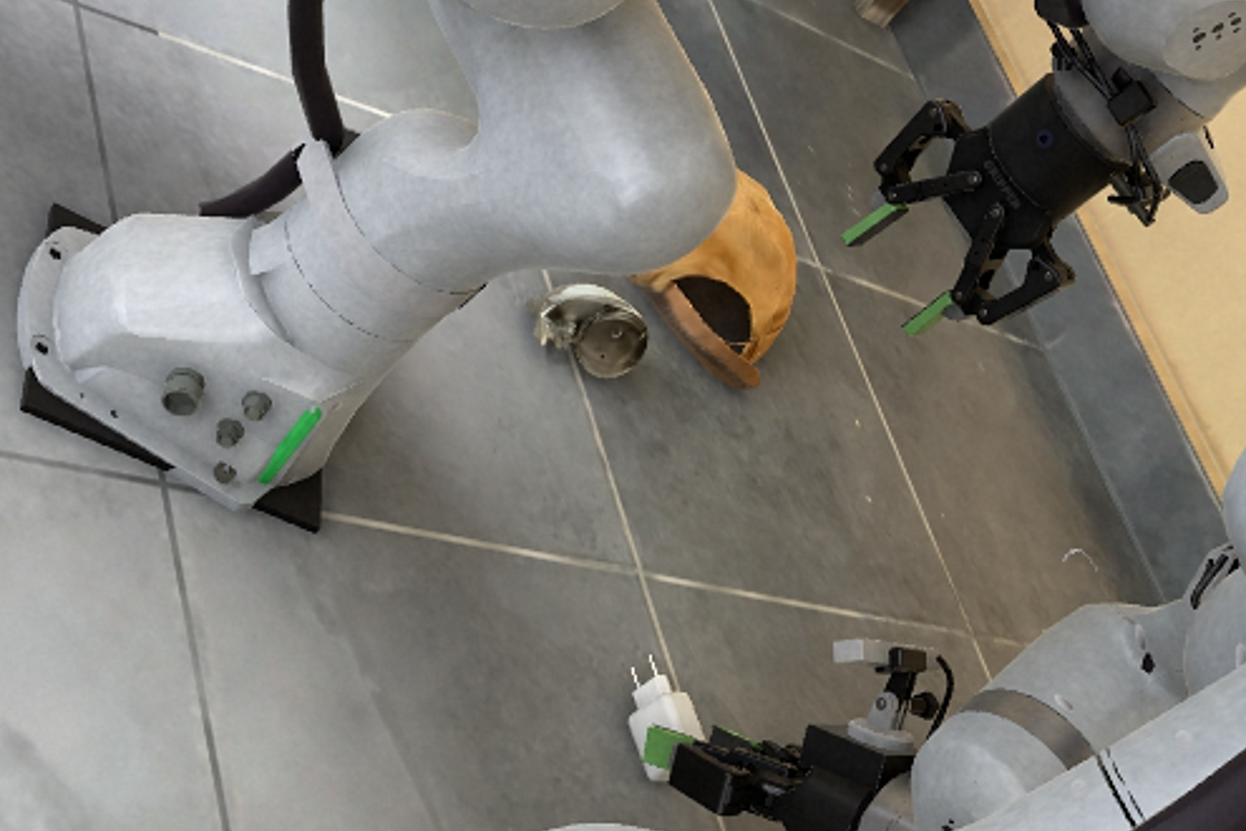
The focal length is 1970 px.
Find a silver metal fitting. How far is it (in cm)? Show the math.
Location: (607, 338)
Endpoints: (535, 294), (641, 356)
Size in the image = √((641 - 535)² + (356 - 294)²) = 123 px
Real size ≈ 10.0 cm
Distance = focal length · real size / size in the image = 1970 · 10.0 / 123 = 160.2 cm
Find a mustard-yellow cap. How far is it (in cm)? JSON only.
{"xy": [733, 250], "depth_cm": 163.5}
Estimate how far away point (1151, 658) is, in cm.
103.5
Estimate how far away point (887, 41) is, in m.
2.341
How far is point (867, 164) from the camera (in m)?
2.099
